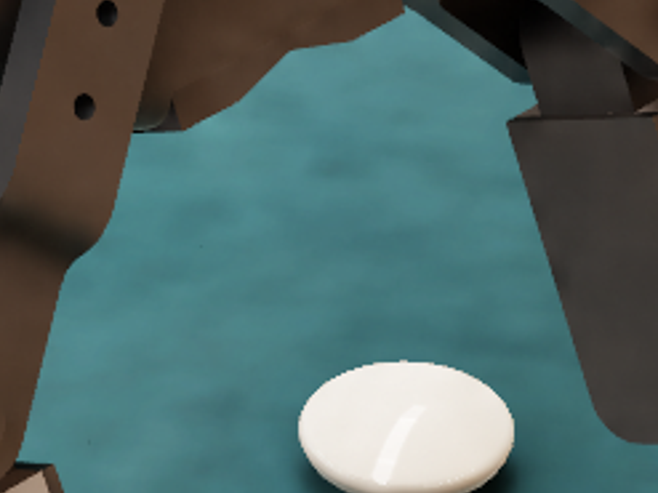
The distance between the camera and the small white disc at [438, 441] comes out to 25.6 inches.
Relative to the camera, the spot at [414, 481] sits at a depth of 25.4 inches.
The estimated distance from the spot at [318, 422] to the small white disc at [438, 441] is 0.7 inches.
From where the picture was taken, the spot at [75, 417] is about 26.4 inches away.
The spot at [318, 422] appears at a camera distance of 25.8 inches.
